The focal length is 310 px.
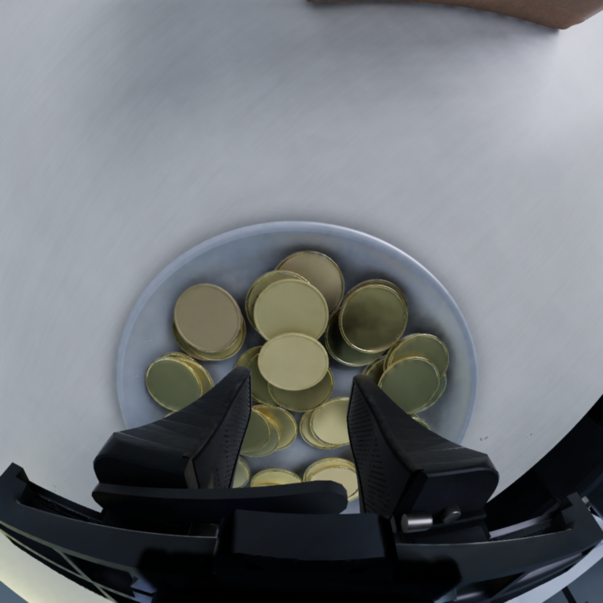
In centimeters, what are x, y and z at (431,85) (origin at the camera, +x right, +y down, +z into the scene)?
(6.8, -11.3, 12.5)

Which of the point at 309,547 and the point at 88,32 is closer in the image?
the point at 309,547

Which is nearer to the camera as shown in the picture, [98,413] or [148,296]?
[148,296]

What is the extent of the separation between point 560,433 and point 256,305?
265mm

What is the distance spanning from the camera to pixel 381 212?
0.142 m

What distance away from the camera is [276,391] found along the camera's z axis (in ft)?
0.508

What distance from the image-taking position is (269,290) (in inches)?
5.32

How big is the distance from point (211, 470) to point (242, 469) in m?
0.123

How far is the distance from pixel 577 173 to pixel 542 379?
0.142m

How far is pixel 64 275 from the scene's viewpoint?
0.486 ft

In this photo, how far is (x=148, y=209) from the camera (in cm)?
14.1

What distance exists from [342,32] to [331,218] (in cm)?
10.4

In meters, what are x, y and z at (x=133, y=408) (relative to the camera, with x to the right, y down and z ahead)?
(-0.096, 0.061, 0.153)

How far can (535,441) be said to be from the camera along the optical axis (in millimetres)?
180

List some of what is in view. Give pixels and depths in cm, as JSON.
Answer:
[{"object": "dull brownish-gold coin", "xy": [214, 325], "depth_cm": 14.4}, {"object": "gold coin", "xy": [282, 353], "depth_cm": 14.3}]

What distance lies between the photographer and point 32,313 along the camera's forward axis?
0.154m

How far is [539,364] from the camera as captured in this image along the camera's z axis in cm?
16.3
